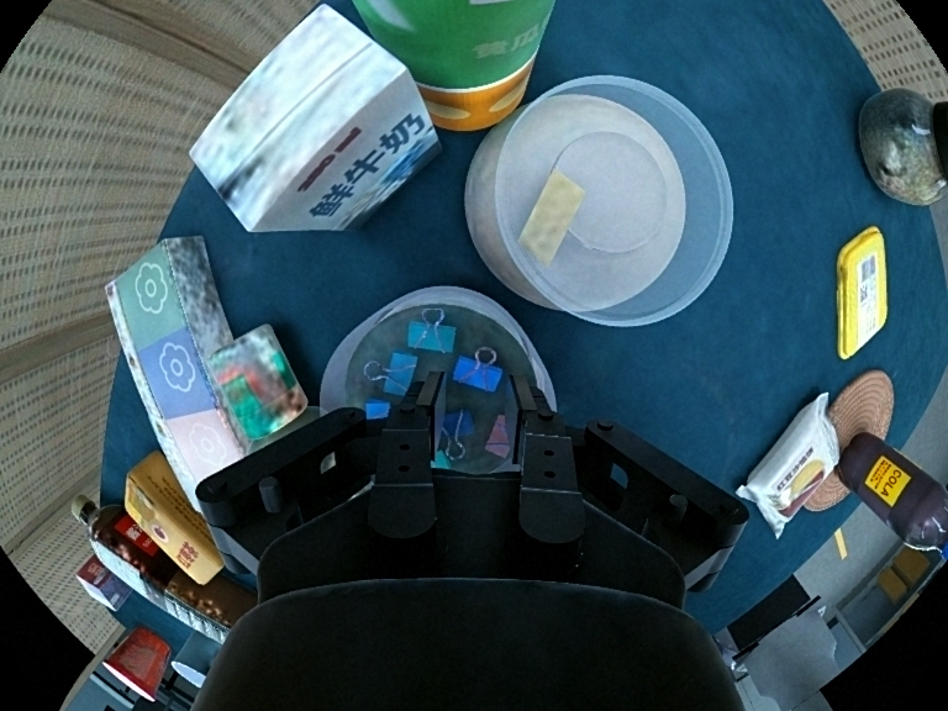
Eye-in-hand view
[request] From the tips of the fingers, how far forward along the approach axis is the binder clip at (465,370) (m)?
[reply] 0.007 metres.
[request] Is moving up or moving down in the wrist cam view what aims the gripper at the binder clip at (465,370)?
[reply] Up.
[request] I want to know the distance between the gripper fingertips and the white snack packet. Give it in m.
[reply] 0.261 metres.
[request] If the gripper were to line up with pixel (379,178), would it shift left or right?
[reply] Left.
[request] Pixel (272,432) vs pixel (163,527), closer to tool tip?
[reply] Pixel (272,432).
